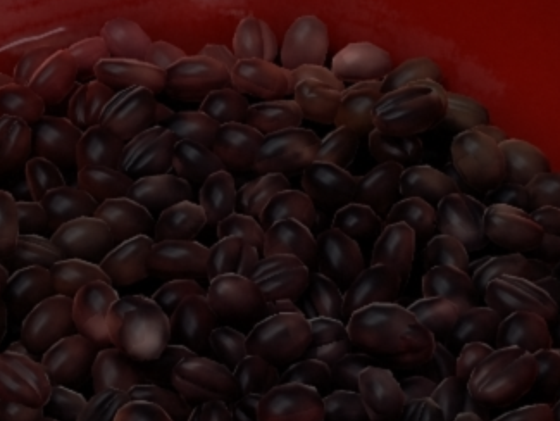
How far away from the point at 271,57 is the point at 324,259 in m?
0.042

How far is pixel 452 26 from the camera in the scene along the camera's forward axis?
653mm

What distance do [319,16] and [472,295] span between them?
60 millimetres

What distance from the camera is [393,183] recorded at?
63.3 cm

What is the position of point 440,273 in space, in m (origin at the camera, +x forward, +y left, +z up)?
(0.618, -0.021, -0.008)

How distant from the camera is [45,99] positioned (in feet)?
2.118

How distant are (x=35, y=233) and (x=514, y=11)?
73 mm

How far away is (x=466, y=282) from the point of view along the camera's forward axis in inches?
24.32

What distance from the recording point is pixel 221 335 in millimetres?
610

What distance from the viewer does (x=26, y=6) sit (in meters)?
0.659

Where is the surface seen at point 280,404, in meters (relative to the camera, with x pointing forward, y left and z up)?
(0.594, 0.000, -0.024)

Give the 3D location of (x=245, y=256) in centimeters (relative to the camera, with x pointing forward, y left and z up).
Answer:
(62.2, 0.4, -0.6)

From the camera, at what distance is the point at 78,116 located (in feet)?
2.112

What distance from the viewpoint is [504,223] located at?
0.623 m

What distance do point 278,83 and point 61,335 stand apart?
2.16 inches

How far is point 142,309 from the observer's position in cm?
60.6
